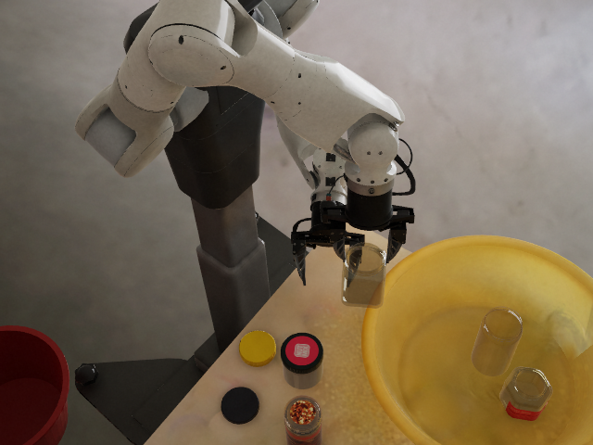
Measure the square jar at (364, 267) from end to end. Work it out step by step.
Real span ~ 11.3 cm
Opposite edges: (361, 306), (366, 242)
Span in pixels = sqrt((366 - 361)**2 + (306 - 242)**2) = 64 px
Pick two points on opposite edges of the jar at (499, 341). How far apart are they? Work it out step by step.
Real span ~ 7.3 cm
Opposite edges: (477, 334), (516, 347)
Span in pixels = sqrt((516 - 477)**2 + (347 - 334)**2) = 41 px
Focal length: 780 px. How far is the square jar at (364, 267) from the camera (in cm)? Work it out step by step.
Distance = focal length * real span / span in pixels = 780 * 11.3 / 64 = 137.7 cm
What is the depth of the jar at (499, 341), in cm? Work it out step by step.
Distance = focal length * real span / span in pixels = 780 * 7.3 / 41 = 138.9 cm
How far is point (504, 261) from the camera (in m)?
1.517
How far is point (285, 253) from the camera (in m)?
2.448
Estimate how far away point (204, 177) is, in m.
1.438
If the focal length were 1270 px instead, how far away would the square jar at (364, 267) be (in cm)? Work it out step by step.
Distance = focal length * real span / span in pixels = 1270 * 11.3 / 64 = 224.2 cm
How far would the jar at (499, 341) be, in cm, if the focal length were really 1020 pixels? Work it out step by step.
Distance = focal length * real span / span in pixels = 1020 * 7.3 / 41 = 181.6 cm
